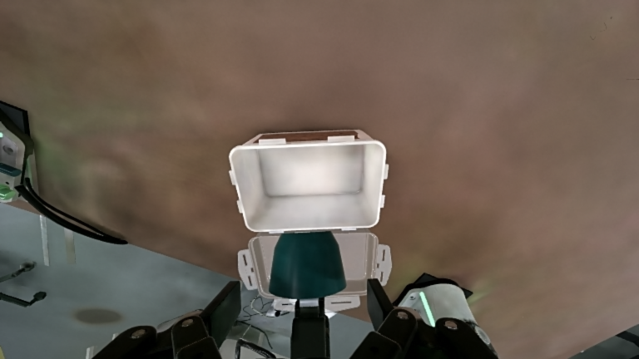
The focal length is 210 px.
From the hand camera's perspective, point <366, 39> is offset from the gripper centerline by 29 cm up.
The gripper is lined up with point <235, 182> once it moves 12 cm left and 7 cm up.
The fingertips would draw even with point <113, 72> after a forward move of 18 cm.
